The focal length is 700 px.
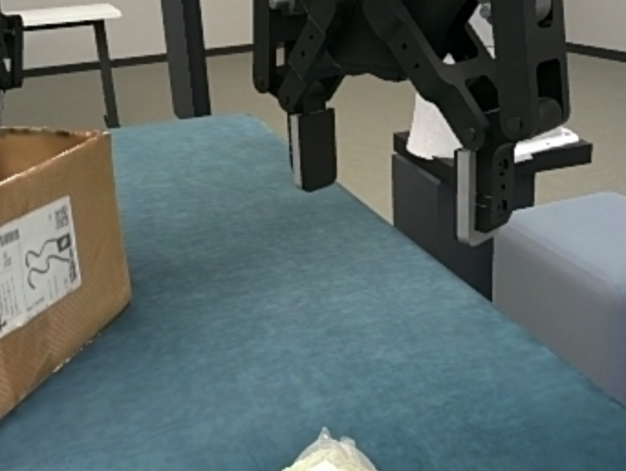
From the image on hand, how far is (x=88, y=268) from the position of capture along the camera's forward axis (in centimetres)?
55.7

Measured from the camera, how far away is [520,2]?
0.214m

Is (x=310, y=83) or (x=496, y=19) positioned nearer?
(x=496, y=19)

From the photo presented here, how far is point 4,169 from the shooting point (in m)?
0.614

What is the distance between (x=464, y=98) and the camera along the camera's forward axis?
0.242 m

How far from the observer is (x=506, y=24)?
0.220 metres

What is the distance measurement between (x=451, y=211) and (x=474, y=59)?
64.6cm

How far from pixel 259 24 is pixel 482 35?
582 millimetres

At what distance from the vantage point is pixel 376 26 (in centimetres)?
25.1

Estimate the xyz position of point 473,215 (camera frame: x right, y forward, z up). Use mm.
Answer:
(59, 261, 8)

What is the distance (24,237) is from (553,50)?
385 millimetres

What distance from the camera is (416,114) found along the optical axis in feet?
2.989

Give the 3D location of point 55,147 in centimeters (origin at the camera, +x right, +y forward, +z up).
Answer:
(-21.8, 58.2, 7.5)

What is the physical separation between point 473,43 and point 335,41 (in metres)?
0.056

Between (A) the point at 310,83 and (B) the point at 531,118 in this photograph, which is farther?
(A) the point at 310,83

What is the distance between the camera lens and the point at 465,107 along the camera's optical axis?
24.2cm
